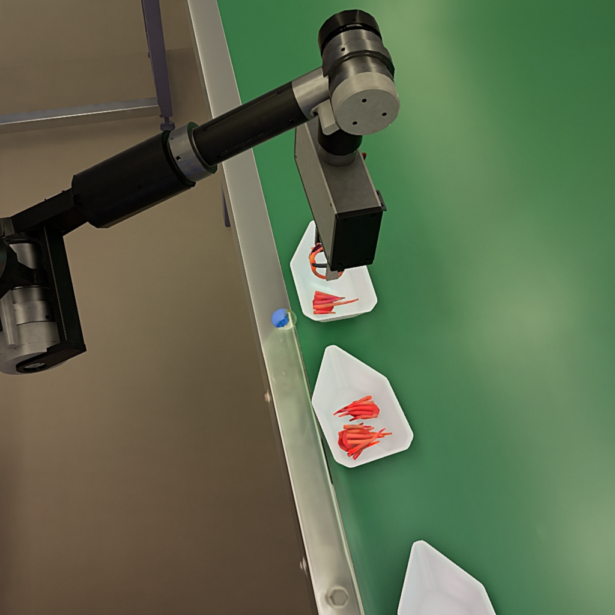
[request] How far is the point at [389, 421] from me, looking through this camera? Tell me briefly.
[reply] Its depth is about 34.2 in.
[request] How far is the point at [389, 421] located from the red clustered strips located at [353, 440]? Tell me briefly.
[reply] I get 1.9 in.
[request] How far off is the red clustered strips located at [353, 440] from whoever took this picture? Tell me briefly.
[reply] Roughly 33.2 in from the viewpoint.
